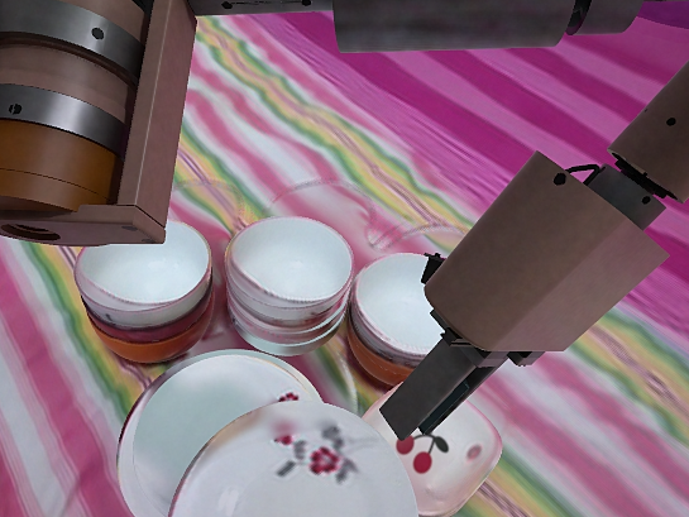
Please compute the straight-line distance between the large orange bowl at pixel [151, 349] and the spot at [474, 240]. ~38.2 centimeters
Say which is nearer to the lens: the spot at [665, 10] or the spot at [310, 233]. the spot at [310, 233]
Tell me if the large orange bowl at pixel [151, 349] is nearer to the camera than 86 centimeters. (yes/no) yes
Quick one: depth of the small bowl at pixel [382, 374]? ~53.3 centimeters
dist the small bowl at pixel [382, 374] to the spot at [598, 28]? ~39.0 centimeters
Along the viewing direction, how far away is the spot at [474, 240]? ~24.0 centimeters
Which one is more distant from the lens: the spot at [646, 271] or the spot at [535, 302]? the spot at [646, 271]
